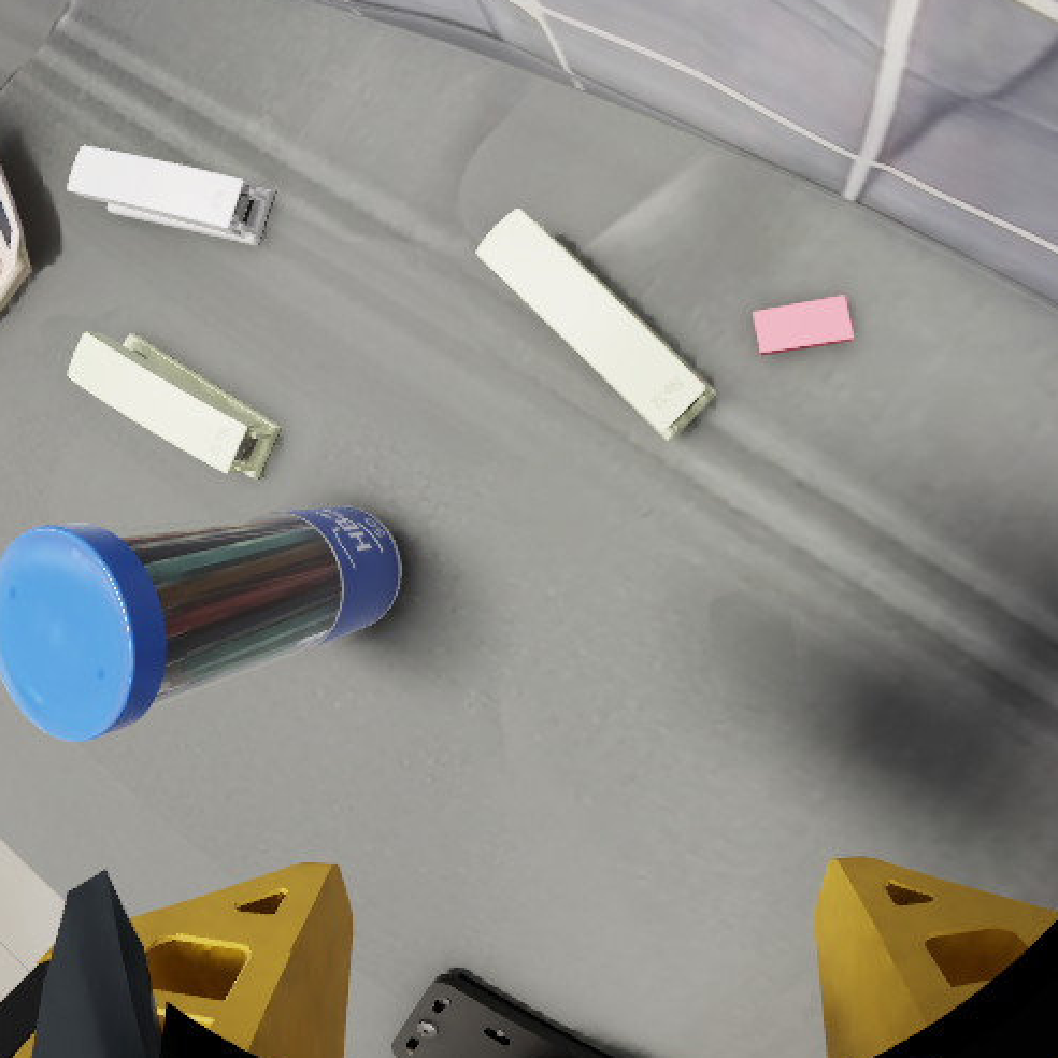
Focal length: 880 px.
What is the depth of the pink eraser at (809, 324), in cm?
39.7
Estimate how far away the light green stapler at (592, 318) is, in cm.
38.9
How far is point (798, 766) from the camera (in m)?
0.376
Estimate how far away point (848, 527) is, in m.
0.377
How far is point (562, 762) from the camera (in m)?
0.401
